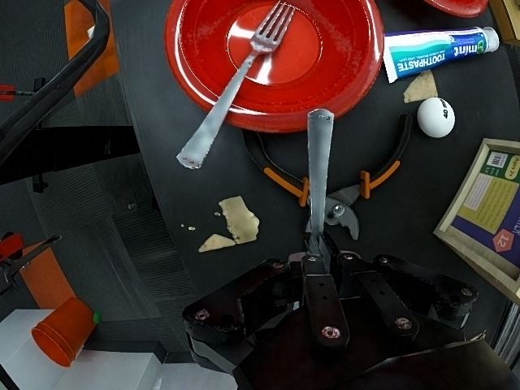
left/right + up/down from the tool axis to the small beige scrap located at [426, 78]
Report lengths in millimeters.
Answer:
Right: 136 millimeters, up: 145 millimeters.
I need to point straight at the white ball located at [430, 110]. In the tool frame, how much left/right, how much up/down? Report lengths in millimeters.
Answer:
Right: 117 millimeters, up: 105 millimeters.
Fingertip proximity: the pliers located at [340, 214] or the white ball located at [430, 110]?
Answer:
The pliers.
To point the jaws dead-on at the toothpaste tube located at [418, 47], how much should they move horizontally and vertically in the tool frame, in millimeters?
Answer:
Right: 112 millimeters, up: 169 millimeters.
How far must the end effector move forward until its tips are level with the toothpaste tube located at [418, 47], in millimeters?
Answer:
54 millimeters.
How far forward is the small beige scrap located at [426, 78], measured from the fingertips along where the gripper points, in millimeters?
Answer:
77 millimeters.
